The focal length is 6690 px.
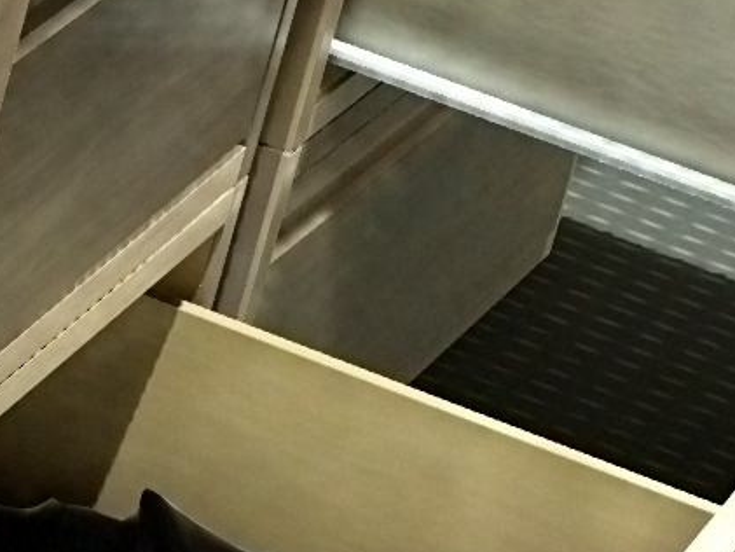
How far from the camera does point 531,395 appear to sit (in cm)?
372.3

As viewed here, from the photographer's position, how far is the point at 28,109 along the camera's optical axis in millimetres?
2762

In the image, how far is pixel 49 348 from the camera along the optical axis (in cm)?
294.3

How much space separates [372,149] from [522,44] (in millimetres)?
242

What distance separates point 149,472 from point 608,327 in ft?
2.252

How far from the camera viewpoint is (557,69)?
3.212 m

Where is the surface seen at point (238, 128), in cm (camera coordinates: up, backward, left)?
(6.9, -314.5, 6.1)

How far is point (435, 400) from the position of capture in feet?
10.364

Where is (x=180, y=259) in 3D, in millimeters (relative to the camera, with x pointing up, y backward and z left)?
(8, -3123, 87)

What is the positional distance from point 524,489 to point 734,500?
14.0 cm

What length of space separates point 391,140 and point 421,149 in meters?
0.033

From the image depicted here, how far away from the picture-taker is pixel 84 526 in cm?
314.8

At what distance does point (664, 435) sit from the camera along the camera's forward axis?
3.719 m

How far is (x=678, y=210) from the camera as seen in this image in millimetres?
4053

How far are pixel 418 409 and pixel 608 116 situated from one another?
176 millimetres

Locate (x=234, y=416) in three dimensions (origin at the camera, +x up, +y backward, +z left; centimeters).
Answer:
(-6.7, -318.6, 6.3)

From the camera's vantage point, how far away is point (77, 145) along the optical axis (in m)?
2.863
